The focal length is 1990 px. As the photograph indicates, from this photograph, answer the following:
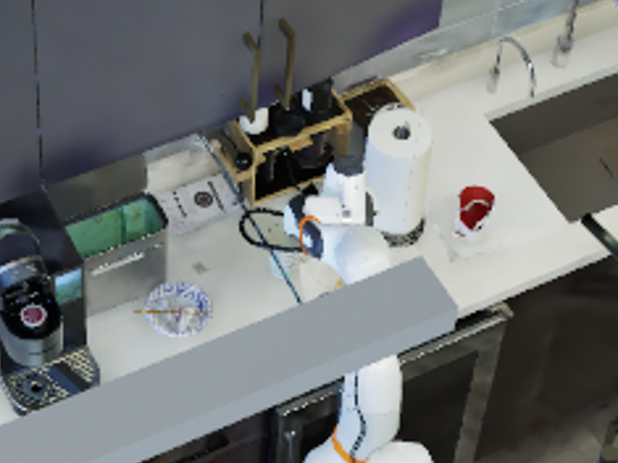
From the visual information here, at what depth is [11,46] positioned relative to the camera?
3.529 meters

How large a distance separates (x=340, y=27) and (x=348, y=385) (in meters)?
0.749

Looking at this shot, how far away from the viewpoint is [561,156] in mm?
5125

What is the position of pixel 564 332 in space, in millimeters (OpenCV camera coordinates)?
(622, 246, 4878)

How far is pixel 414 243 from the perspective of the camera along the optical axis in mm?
4619

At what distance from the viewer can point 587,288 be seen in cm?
476.6

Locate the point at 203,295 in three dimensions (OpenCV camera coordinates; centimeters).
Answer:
(-23.4, 14.3, 443.8)

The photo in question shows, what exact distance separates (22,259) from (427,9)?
0.983 m

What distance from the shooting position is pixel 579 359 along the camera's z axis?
503.2 cm

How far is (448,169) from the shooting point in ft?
15.638

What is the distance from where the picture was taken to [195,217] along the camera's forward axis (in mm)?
4613

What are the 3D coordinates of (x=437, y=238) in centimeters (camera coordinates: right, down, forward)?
(29.9, 1.5, 463.3)

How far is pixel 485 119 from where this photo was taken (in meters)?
4.875

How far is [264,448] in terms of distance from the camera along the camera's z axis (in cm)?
454.0

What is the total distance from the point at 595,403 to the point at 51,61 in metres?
2.207
